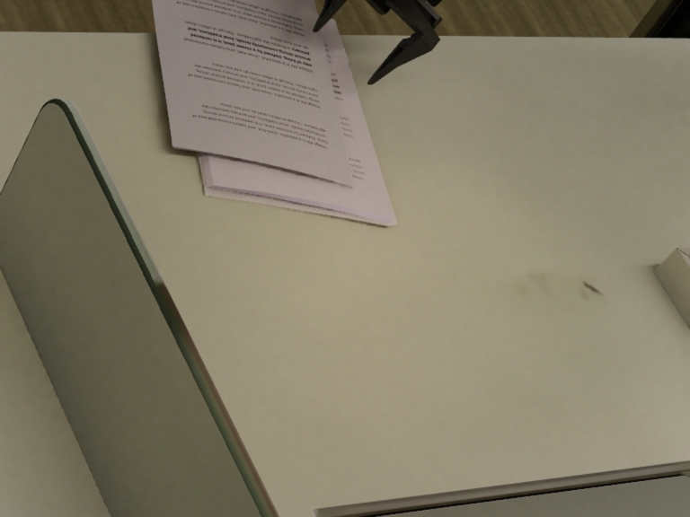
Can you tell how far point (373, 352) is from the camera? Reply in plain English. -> Point (373, 352) appears at a camera distance of 2.60 meters.
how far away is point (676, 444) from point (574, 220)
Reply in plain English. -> The distance of point (574, 220) from point (676, 444) is about 0.31 meters.
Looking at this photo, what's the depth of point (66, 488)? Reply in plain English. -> The camera sees point (66, 488) at a depth of 2.31 meters.
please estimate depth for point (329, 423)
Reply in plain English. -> Point (329, 423) appears at a camera distance of 2.51 meters.
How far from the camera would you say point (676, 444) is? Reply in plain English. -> Point (676, 444) has a depth from the camera of 2.73 meters.
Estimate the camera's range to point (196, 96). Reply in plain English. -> The range from the camera to point (196, 96) is 2.71 meters.
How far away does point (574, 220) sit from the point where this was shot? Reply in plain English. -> Point (574, 220) is at a depth of 2.90 meters.
